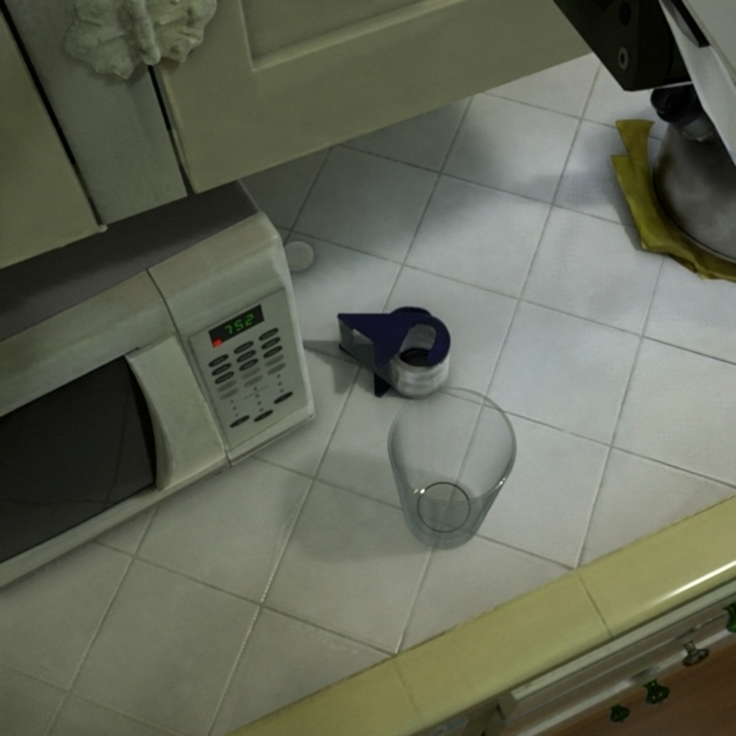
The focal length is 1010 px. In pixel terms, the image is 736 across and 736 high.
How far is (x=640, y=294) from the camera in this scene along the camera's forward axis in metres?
0.89

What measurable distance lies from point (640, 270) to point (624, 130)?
5.51 inches

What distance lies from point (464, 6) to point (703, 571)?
480 mm

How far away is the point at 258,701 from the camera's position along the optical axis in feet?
2.41

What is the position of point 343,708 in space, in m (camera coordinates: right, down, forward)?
(-0.017, 0.245, 0.727)

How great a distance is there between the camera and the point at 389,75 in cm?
50.9

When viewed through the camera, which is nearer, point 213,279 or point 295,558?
point 213,279

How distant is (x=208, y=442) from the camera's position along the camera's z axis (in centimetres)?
69.4

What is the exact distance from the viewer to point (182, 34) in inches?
16.87

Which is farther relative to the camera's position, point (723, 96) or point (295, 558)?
point (295, 558)

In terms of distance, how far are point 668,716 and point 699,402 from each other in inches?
36.66

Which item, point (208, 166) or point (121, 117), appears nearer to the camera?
point (121, 117)

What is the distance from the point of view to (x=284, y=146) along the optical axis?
52.2cm

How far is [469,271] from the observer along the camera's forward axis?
90.2 centimetres

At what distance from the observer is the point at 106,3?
15.71 inches

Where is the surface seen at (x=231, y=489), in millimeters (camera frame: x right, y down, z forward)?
(-110, 97, 811)

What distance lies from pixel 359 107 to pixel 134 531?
1.387ft
